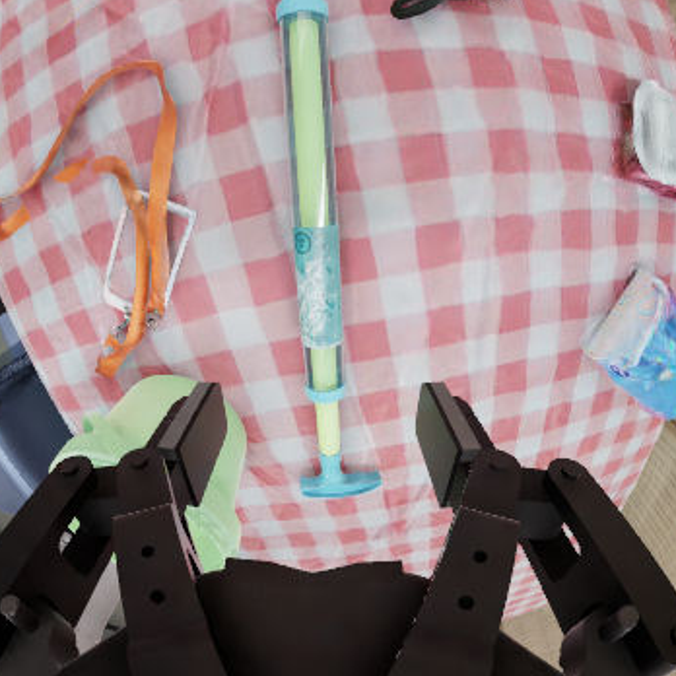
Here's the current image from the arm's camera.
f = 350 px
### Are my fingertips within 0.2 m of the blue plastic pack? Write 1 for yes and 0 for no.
0

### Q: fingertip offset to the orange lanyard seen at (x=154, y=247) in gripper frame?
To get to the orange lanyard: 0.119 m to the left, 0.041 m up and 0.128 m forward.

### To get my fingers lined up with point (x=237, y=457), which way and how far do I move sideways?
Just about 0.068 m to the left.

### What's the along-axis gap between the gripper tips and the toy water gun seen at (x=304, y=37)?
About 0.099 m along the axis.

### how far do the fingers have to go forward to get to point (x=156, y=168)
Point (x=156, y=168) is 0.127 m ahead.

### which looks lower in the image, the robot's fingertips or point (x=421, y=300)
The robot's fingertips are lower in the image.

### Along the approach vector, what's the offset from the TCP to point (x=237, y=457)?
Approximately 0.103 m.

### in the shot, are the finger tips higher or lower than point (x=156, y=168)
The finger tips are lower in the shot.

